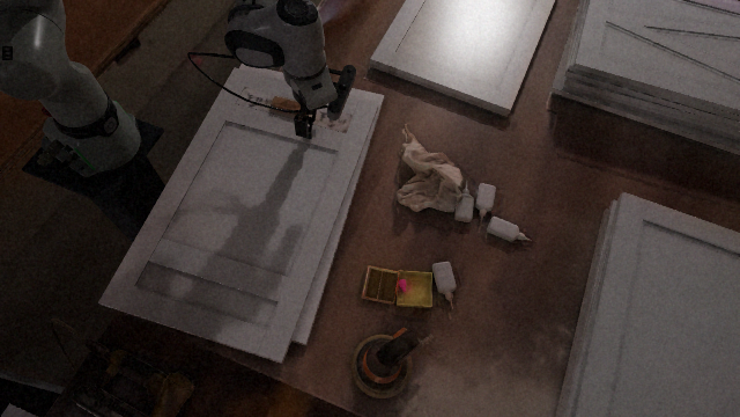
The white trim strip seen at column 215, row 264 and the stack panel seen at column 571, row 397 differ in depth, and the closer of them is the stack panel.
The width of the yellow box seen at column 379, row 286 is seven centimetres.
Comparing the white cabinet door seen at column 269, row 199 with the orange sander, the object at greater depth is the white cabinet door.
